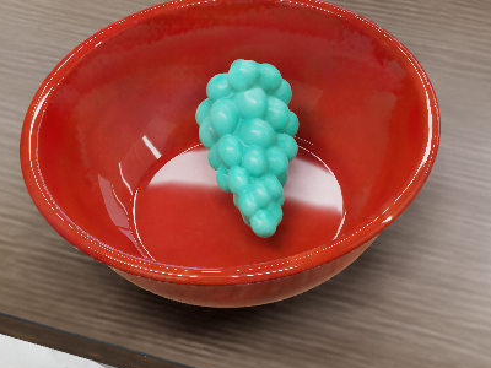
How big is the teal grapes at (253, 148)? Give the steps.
Real size ≈ 7.1 cm
Edge pixels: (233, 62), (273, 234)
Size in the image = sqrt((273 - 233)^2 + (234 - 62)^2) = 177 px
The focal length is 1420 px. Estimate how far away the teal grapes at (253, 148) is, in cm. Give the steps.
Distance from the camera = focal length * real size / size in the image = 1420 * 7.1 / 177 = 57.0 cm
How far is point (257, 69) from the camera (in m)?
0.569
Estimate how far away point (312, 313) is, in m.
0.540
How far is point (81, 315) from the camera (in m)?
0.541
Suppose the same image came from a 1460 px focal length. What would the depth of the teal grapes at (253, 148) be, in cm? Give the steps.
Distance from the camera = focal length * real size / size in the image = 1460 * 7.1 / 177 = 58.6 cm
